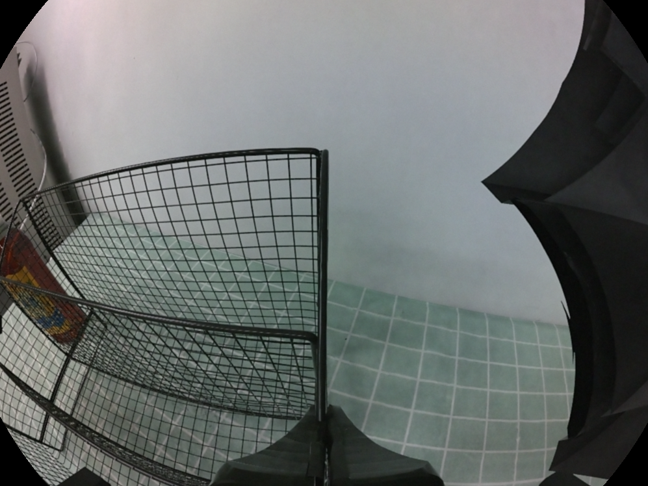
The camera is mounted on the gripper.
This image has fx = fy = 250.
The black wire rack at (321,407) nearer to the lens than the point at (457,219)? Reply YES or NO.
YES
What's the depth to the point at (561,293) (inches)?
9.6 inches
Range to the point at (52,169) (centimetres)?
60.6 centimetres
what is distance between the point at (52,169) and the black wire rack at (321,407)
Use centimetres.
132.5 centimetres
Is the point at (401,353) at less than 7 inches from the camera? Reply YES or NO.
NO
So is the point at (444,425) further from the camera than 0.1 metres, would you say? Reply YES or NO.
YES
